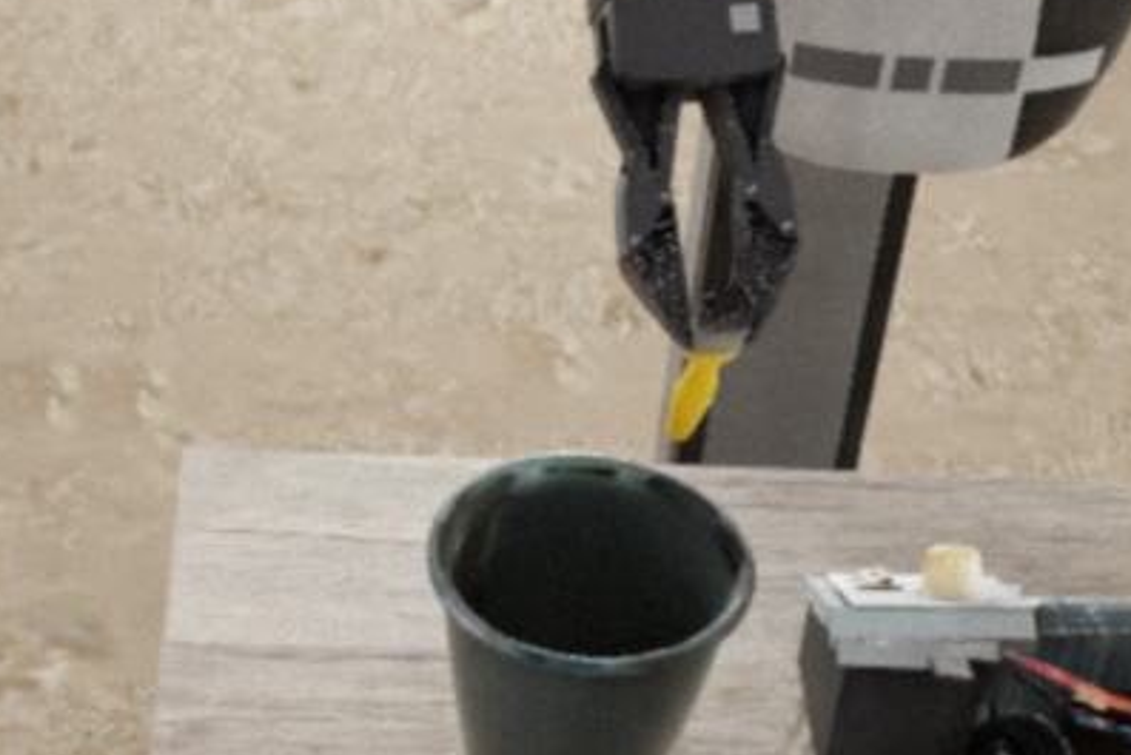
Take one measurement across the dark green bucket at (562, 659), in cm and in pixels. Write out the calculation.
True size ~ 15.8 cm
Edges: (430, 578), (691, 709)
Apparent size = sqrt((691 - 430)**2 + (709 - 578)**2) = 292 px
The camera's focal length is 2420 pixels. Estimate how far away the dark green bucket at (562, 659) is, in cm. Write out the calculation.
Depth = focal length * true size / apparent size = 2420 * 15.8 / 292 = 130.9 cm
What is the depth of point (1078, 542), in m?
1.60
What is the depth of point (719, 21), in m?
1.15
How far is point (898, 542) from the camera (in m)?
1.59
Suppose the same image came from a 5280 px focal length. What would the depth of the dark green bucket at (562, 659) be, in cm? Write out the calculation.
Depth = focal length * true size / apparent size = 5280 * 15.8 / 292 = 285.7 cm
